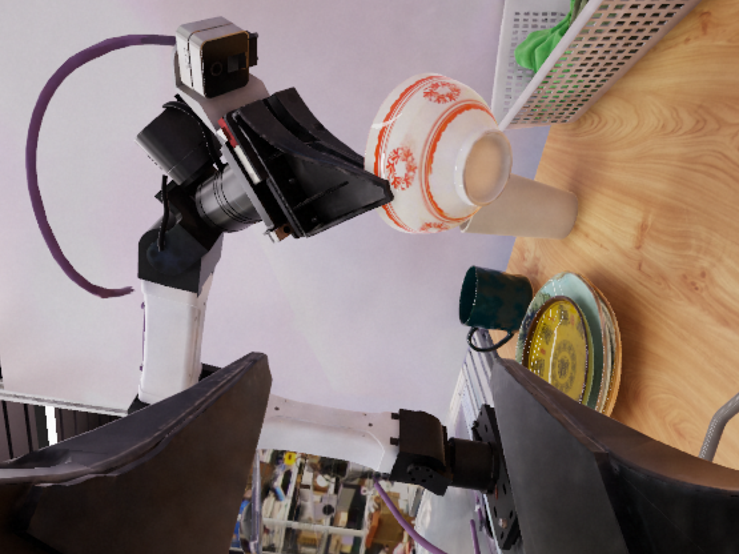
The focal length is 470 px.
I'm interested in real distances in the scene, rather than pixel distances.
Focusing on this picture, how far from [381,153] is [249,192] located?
108 millimetres

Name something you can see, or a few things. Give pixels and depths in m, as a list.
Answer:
- dark green mug (482,293): 0.626 m

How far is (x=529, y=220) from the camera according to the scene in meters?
0.55

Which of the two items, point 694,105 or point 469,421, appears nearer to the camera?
point 694,105

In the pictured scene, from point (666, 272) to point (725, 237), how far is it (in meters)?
0.06

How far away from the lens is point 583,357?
43.7 centimetres

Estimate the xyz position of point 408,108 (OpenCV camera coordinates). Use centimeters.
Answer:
(2.5, -10.6, 29.2)

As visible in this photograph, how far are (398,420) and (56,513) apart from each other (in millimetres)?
579

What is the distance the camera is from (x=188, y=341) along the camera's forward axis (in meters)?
0.50

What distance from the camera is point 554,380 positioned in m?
0.49

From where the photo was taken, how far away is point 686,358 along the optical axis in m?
0.34

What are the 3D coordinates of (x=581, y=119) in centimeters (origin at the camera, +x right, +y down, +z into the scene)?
(27.4, -20.4, 59.1)

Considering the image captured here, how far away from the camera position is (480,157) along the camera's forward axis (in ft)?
0.98

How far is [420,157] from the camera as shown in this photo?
29.0 centimetres

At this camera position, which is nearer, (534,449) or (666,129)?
(534,449)

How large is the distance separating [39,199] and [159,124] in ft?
0.34

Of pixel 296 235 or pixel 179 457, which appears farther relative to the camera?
pixel 296 235

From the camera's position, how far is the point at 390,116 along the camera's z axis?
0.30m
